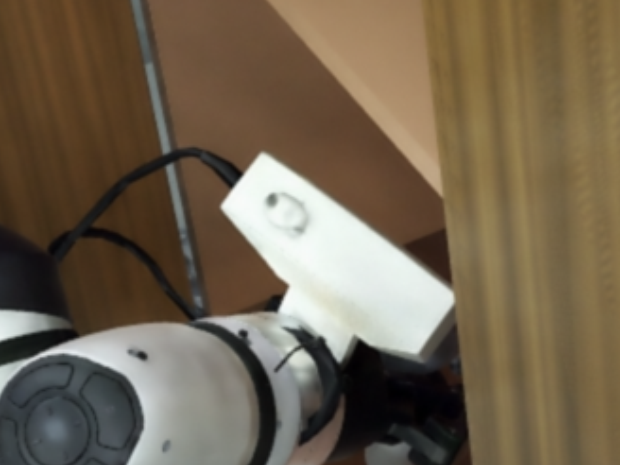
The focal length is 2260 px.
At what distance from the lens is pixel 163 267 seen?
4.768 ft

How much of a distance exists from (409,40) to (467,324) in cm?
20.2

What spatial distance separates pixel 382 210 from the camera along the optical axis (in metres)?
1.513

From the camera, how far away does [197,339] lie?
104.2 centimetres

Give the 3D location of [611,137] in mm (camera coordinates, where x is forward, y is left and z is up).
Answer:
(733, -98, 31)

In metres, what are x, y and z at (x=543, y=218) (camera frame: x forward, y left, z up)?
(0.816, -0.084, 0.005)

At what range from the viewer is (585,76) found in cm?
73.5

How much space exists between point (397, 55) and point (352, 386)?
6.40 inches

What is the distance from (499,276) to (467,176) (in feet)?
0.137

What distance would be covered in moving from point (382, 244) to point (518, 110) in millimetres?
317

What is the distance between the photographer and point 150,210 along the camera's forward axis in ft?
4.670

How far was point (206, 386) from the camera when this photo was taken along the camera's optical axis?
3.342ft

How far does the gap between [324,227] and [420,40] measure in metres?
0.106

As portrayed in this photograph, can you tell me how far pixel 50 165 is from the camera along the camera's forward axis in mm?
1352

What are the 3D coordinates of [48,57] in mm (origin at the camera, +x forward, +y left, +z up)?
(1315, 150, 101)

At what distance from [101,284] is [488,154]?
615mm

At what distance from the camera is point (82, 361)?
99.1 cm

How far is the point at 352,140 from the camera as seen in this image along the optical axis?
1469 millimetres
